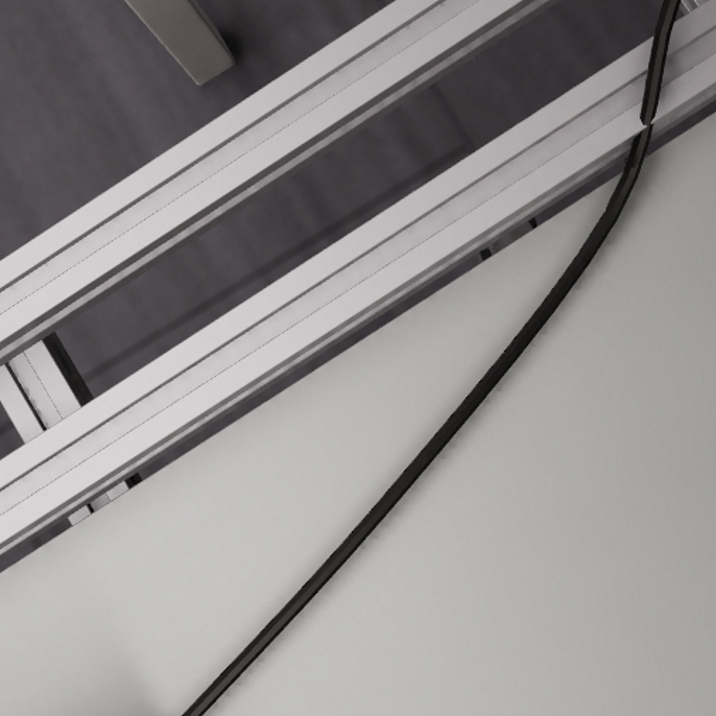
- the surface at (561, 636) observed depth: 65.7 centimeters
- estimated depth of the black wire seen at (564, 288): 66.7 centimeters
- the surface at (565, 650) distance from lens: 65.6 centimeters
